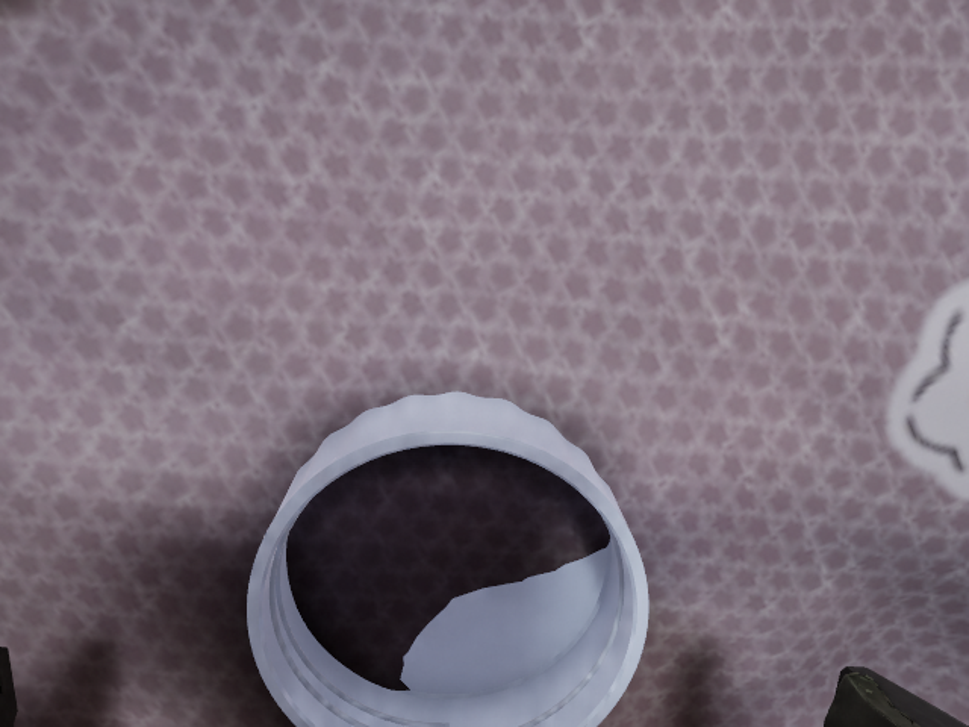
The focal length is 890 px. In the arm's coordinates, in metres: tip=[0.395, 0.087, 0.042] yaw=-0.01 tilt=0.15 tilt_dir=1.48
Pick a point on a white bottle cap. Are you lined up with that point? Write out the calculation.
White bottle cap: pixel (568, 655)
Going straight down, the gripper lands at: (427, 559)
Error right in the picture ≈ 0.021 m
Error up in the picture ≈ -0.015 m
Picture right, in the arm's axes = (cos(yaw), sin(yaw)) = (cos(-0.01), sin(-0.01)) = (1.000, -0.010)
Picture up, in the arm's axes = (-sin(yaw), cos(yaw)) = (0.010, 1.000)
Move = error right * picture right + error up * picture up = 0.021 * (1.000, -0.010) + (-0.015) * (0.010, 1.000) = (0.021, -0.015) m
Target = tip + move = (0.395, 0.087) + (0.021, -0.015) = (0.416, 0.072) m
Distance to move = sqrt(0.021^2 + (-0.015)^2) = 0.026 m
Lined up (within 0.02 m)? 0.026 >= 0.02, so no
